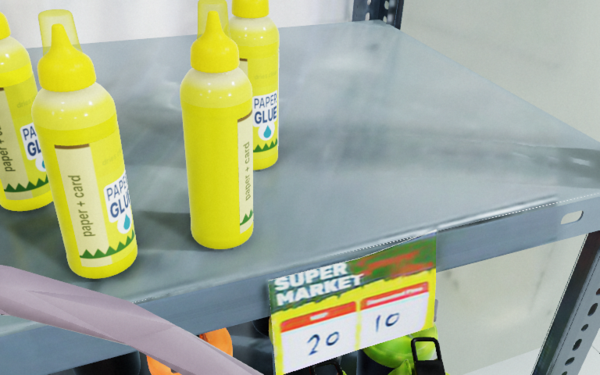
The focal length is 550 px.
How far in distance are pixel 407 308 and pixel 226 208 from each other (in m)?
0.13

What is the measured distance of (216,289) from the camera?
0.866ft

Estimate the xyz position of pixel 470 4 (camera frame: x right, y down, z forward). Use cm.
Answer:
(24.0, -25.7, 77.3)

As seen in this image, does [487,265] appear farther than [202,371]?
Yes

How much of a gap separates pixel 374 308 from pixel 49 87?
201 millimetres

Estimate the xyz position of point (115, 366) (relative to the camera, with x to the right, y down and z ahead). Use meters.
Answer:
(-0.211, 0.204, 0.629)

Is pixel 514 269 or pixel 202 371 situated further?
pixel 514 269

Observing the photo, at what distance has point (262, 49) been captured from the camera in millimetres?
307

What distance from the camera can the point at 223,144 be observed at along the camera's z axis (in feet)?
0.81

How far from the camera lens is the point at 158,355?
3.71 inches

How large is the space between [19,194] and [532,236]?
11.75 inches

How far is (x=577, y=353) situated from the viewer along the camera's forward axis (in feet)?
1.45

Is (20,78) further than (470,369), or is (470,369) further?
(470,369)

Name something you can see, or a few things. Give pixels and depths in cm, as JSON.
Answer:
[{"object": "glue bottle", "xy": [96, 205], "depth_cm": 23.8}]

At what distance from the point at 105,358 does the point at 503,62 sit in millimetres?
768

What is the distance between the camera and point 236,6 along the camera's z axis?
0.990 feet

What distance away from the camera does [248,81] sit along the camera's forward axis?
249 mm

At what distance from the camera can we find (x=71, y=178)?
0.23 metres
